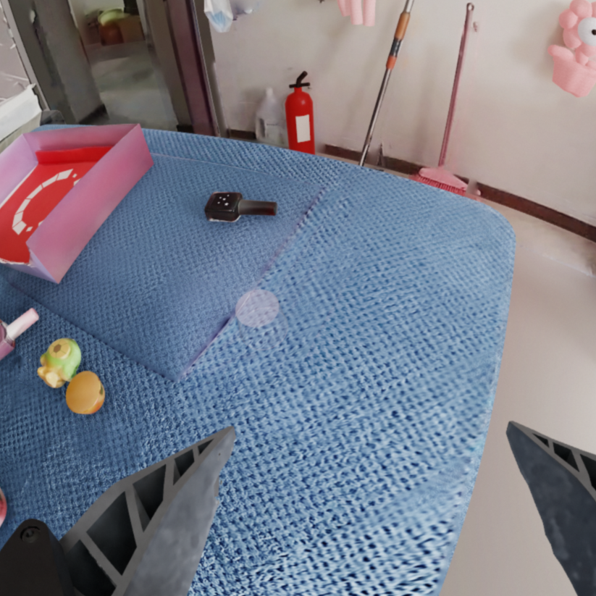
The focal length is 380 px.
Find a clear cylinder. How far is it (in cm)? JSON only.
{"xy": [259, 318], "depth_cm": 29.3}
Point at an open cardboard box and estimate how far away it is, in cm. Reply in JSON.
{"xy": [98, 184], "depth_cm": 37.1}
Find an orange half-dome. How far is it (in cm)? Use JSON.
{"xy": [81, 401], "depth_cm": 26.5}
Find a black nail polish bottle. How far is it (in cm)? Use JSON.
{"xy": [220, 206], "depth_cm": 38.2}
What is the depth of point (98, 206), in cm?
38.3
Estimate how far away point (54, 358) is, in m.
0.276
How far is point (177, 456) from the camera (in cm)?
8.4
